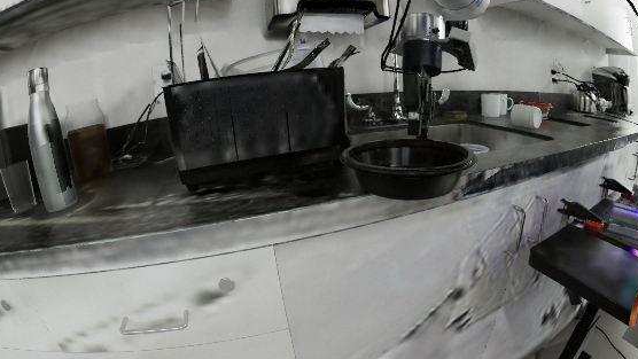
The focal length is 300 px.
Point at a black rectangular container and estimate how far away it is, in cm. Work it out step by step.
Pixel: (240, 112)
Endpoints: (252, 73), (265, 155)
Apparent span = sqrt((265 - 252)^2 + (155 - 73)^2) = 83 px
Actual span ≈ 11.2 cm
Distance = focal length * actual span / apparent span = 300 * 11.2 / 83 = 40.5 cm
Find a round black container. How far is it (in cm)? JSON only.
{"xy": [432, 178], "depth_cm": 32.0}
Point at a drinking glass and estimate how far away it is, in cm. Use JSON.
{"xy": [12, 181], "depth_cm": 36.3}
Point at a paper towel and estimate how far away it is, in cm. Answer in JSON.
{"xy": [348, 20], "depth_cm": 76.5}
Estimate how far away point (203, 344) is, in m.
0.37
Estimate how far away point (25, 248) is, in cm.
25.5
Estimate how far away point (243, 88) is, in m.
0.37
